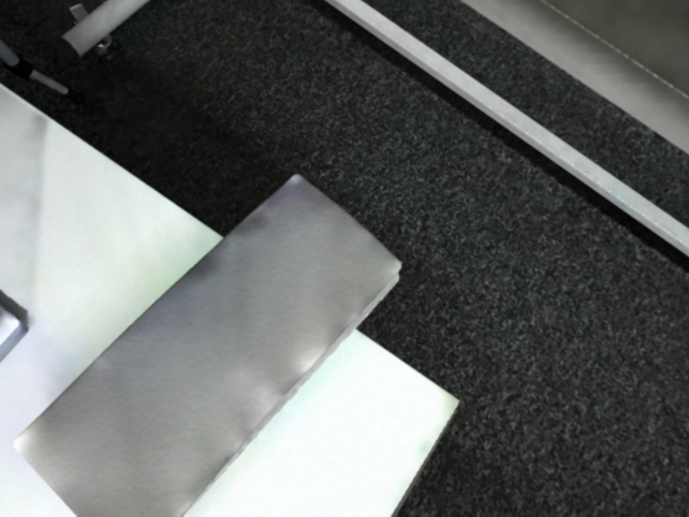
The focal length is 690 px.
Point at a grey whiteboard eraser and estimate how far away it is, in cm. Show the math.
Position in the image: (286, 304)
Opposite edges: (69, 507), (356, 220)
Size in the image = √((356 − 69)² + (507 − 220)²) = 406 px
Physical size ≈ 13.4 cm
Depth = focal length × physical size / size in the image = 690 × 13.4 / 406 = 22.8 cm
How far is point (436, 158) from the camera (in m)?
1.14
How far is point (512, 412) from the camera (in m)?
1.01
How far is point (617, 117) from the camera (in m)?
1.20
